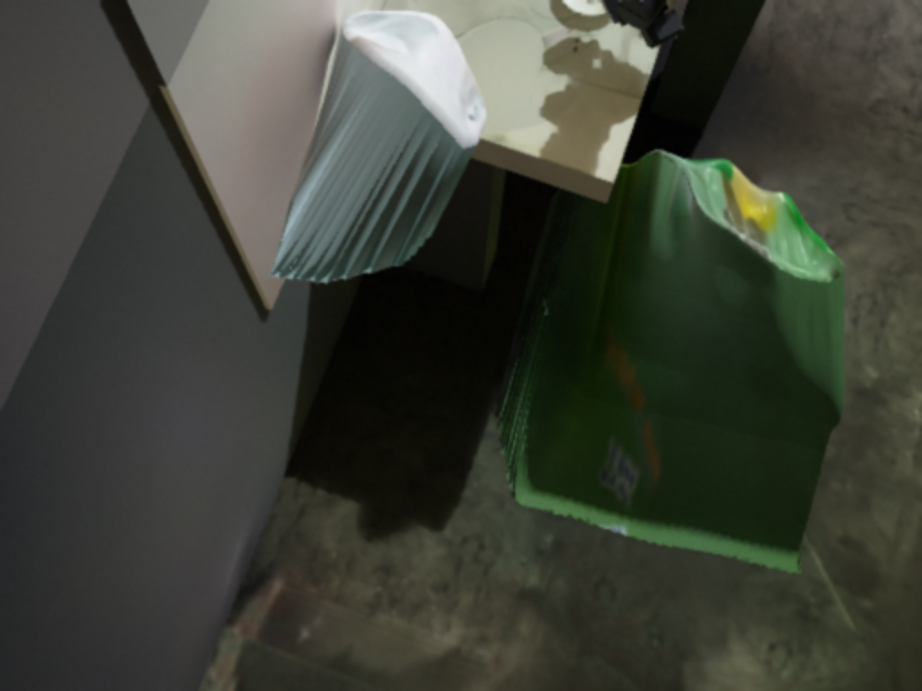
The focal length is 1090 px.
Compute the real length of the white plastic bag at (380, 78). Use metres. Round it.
About 0.4 metres, I think.

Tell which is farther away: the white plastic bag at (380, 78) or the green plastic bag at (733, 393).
The green plastic bag, by depth.

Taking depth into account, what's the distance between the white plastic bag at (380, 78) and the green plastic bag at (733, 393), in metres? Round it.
roughly 0.9 metres

